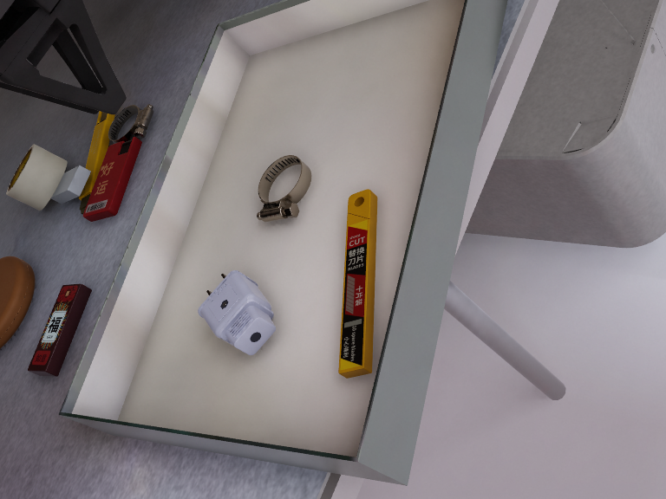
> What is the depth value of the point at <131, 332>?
47.1 cm
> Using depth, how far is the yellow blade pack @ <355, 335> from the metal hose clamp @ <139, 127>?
32.1 cm
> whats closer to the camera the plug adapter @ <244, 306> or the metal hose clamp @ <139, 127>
the plug adapter
